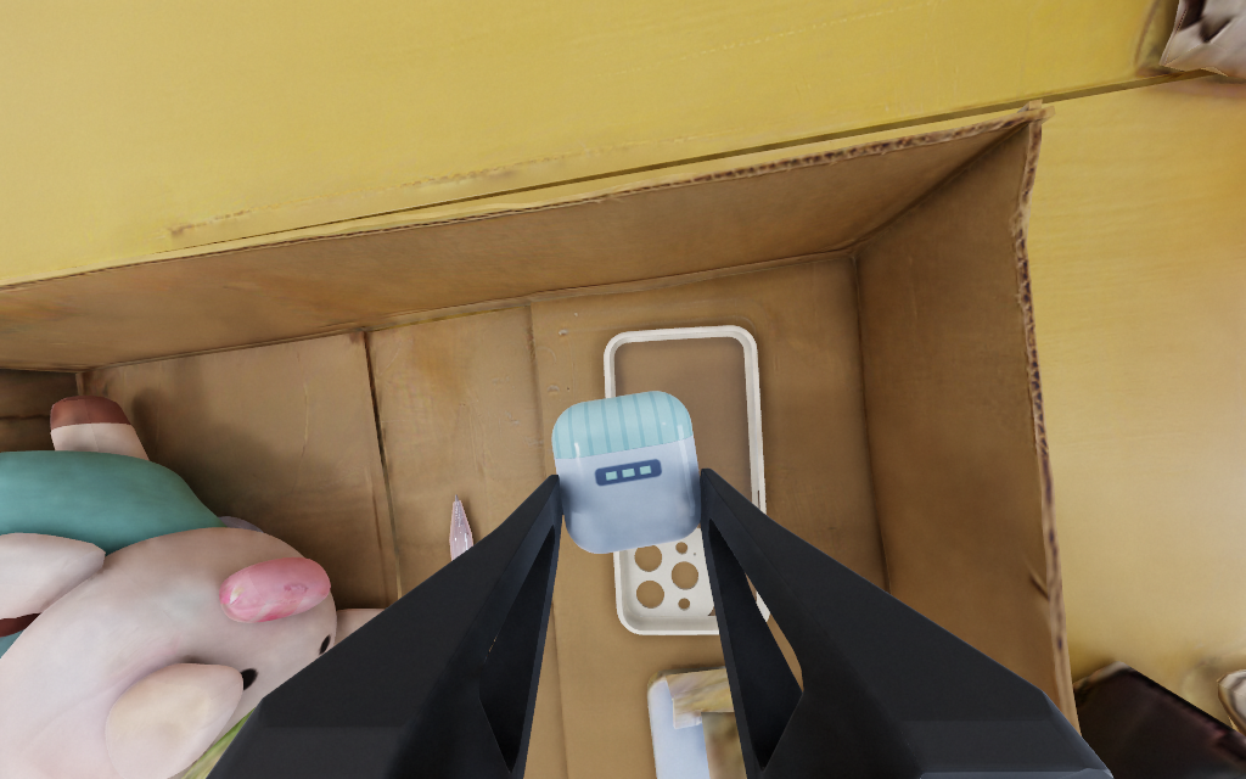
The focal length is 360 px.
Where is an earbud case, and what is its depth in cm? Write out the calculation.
Location: (640, 496)
Edges: (615, 397), (640, 547)
Size in the image = sqrt((640 - 615)^2 + (547 - 397)^2) = 152 px
Physical size: about 4.5 cm
Depth = focal length * physical size / size in the image = 360 * 4.5 / 152 = 10.7 cm
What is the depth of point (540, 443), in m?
0.20
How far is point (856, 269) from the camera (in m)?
0.18
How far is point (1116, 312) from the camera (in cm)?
18.1
